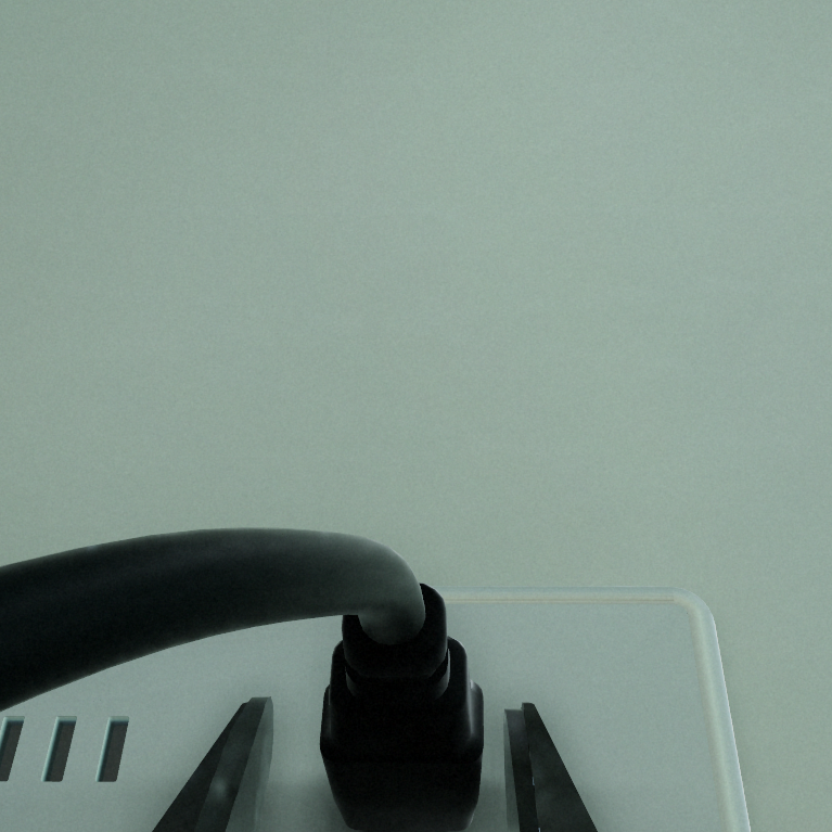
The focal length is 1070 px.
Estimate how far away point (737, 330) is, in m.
0.176
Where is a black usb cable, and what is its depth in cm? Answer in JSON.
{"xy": [107, 594], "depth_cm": 4.4}
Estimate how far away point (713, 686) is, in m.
0.132
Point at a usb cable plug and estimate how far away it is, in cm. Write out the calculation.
Position in the image: (381, 775)
Endpoints: (323, 706), (483, 706)
Size in the image = 483 - 323 = 160 px
Physical size ~ 1.6 cm
Distance = focal length * physical size / size in the image = 1070 * 1.6 / 160 = 10.7 cm
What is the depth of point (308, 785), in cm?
12.4
